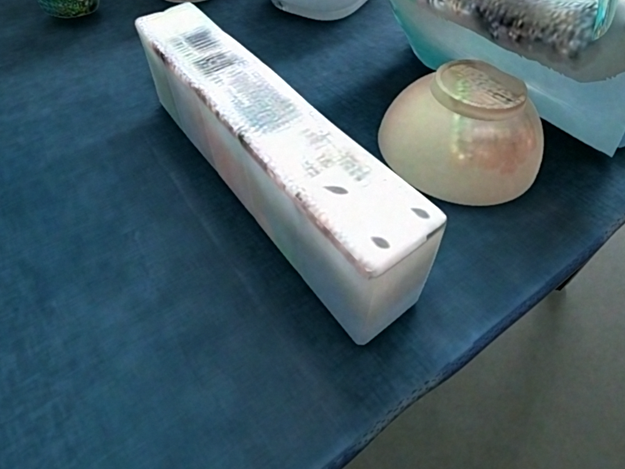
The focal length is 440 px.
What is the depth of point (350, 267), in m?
0.182
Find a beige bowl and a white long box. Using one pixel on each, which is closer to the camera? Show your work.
Beige bowl: pixel (429, 134), depth ≈ 28.3 cm
White long box: pixel (342, 205), depth ≈ 19.2 cm
Depths: 19.2 < 28.3
Answer: white long box
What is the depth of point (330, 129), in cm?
22.8
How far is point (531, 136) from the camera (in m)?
0.276
